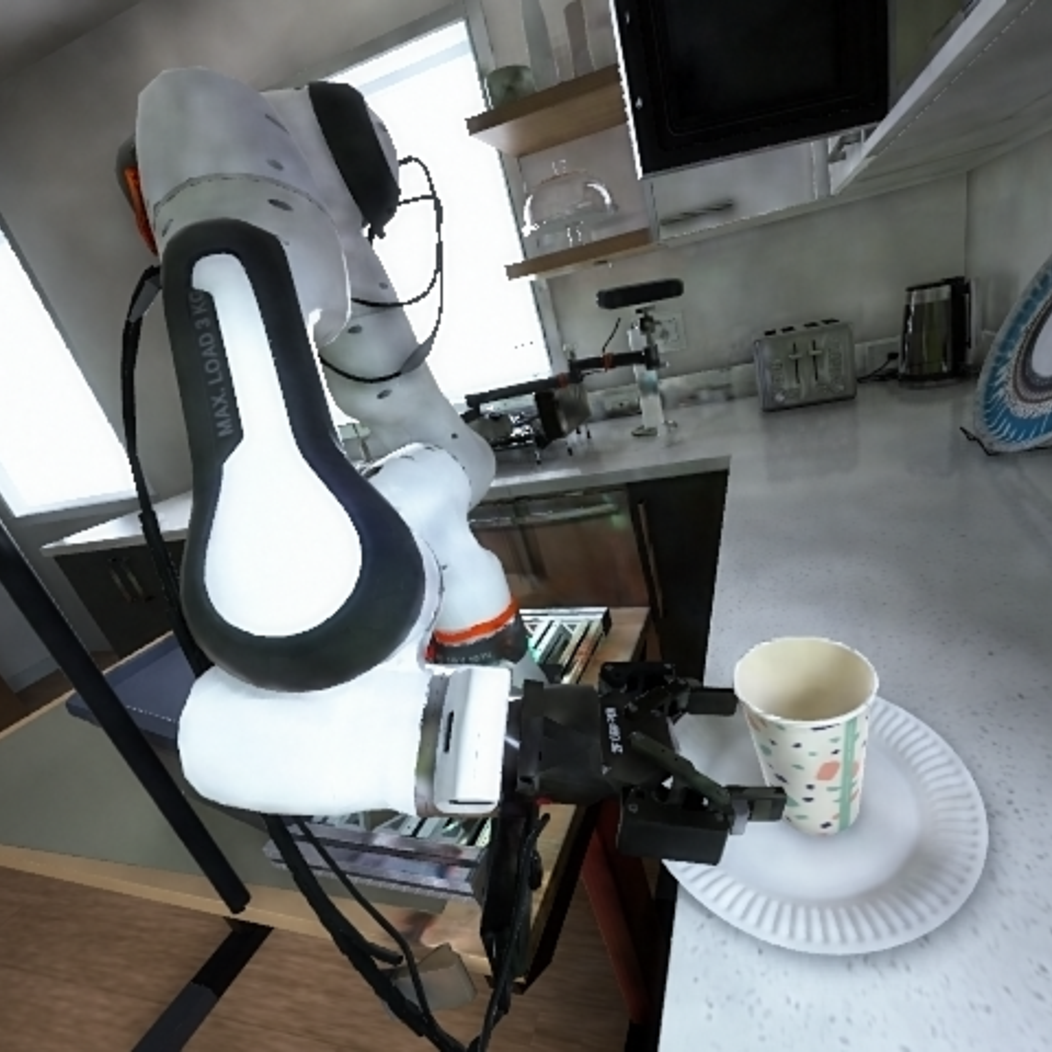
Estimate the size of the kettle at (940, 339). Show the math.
Real size ≈ 23.7 cm
Edges: (940, 278), (940, 379)
Size in the image = 379 - 278 = 101 px
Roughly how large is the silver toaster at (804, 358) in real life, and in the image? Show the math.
Real size ≈ 23.5 cm
Edges: (799, 324), (813, 405)
Size in the image = √((813 - 799)² + (405 - 324)²) = 82 px
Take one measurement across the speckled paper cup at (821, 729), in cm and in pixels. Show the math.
Real size ≈ 7.9 cm
Edges: (756, 753), (869, 713)
Size in the image = √((869 - 756)² + (753 - 713)²) = 120 px
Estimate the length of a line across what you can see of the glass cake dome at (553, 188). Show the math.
Real size ≈ 19.9 cm
Edges: (528, 195), (599, 177)
Size in the image = √((599 - 528)² + (195 - 177)²) = 73 px
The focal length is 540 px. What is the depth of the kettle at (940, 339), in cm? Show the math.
Distance = focal length · real size / size in the image = 540 · 23.7 / 101 = 126.7 cm
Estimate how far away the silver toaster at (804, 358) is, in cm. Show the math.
Distance = focal length · real size / size in the image = 540 · 23.5 / 82 = 154.8 cm
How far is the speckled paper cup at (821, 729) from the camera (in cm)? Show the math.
Distance = focal length · real size / size in the image = 540 · 7.9 / 120 = 35.5 cm
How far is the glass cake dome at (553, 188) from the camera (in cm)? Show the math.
Distance = focal length · real size / size in the image = 540 · 19.9 / 73 = 147.2 cm
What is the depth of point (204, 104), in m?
0.34
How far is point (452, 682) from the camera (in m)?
0.31
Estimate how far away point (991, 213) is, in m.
1.32
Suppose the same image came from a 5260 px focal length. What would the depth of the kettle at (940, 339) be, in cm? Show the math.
Distance = focal length · real size / size in the image = 5260 · 23.7 / 101 = 1234.3 cm
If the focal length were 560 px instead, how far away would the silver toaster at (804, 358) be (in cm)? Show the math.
Distance = focal length · real size / size in the image = 560 · 23.5 / 82 = 160.5 cm
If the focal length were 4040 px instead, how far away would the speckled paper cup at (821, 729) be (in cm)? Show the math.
Distance = focal length · real size / size in the image = 4040 · 7.9 / 120 = 266.0 cm
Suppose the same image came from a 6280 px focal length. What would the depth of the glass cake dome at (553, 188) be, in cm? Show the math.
Distance = focal length · real size / size in the image = 6280 · 19.9 / 73 = 1711.9 cm
